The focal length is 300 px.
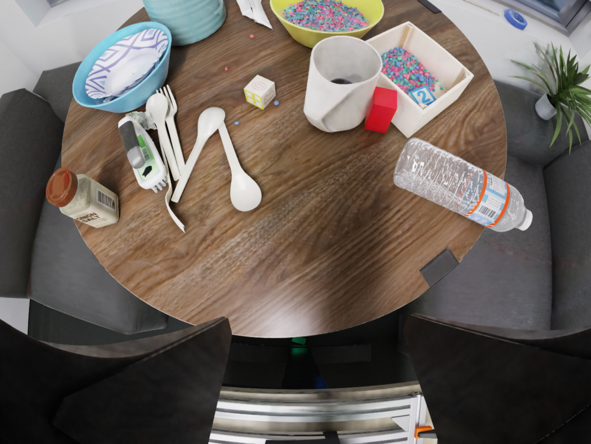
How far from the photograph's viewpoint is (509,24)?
0.72m

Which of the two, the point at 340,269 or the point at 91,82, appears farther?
the point at 91,82

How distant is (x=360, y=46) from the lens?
303 millimetres

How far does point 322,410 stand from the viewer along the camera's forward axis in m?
0.48

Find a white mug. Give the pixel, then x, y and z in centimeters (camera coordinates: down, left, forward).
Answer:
(332, 111), at (-12.8, -4.3, 32.7)

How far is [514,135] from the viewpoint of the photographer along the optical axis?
36.91 inches

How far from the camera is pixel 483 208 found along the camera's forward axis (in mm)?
297

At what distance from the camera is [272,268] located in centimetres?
33.5

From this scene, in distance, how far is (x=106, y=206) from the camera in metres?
0.32

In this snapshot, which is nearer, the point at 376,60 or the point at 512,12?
the point at 376,60

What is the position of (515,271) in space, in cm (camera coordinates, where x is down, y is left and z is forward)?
(19.6, -87.7, 94.6)

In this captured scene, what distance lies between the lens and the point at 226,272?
334mm

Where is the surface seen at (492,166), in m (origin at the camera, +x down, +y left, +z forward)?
(-0.082, -0.290, 0.366)

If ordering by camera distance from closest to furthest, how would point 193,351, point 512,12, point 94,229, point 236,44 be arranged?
point 193,351, point 94,229, point 236,44, point 512,12

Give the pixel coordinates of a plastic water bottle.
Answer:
(461, 189)

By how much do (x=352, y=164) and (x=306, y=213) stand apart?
0.09 metres

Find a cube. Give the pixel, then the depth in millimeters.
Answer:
(263, 86), 363 millimeters

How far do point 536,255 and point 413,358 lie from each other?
4.227 ft

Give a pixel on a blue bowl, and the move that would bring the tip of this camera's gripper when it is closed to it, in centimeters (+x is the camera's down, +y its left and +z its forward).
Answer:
(158, 77), offset (-24.6, 20.4, 24.0)

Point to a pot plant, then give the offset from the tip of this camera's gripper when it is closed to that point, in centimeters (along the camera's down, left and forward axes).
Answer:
(564, 85), offset (-57.0, -103.4, 61.1)

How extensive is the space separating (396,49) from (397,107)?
0.14 m

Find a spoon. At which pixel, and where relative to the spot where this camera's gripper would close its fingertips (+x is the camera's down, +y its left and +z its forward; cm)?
[247,195], offset (-7.3, 6.8, 24.0)

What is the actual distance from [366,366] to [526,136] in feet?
4.03
